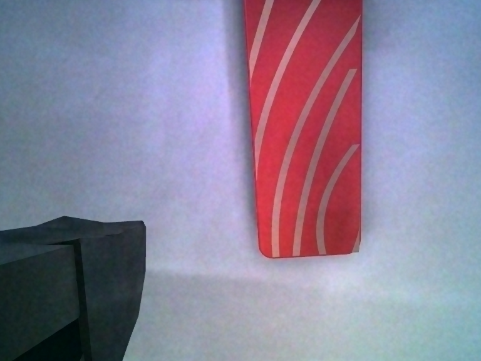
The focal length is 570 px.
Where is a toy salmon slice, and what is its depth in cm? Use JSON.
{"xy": [318, 176], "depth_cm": 13.9}
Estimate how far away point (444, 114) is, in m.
0.146
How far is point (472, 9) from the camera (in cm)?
13.7
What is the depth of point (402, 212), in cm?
15.5
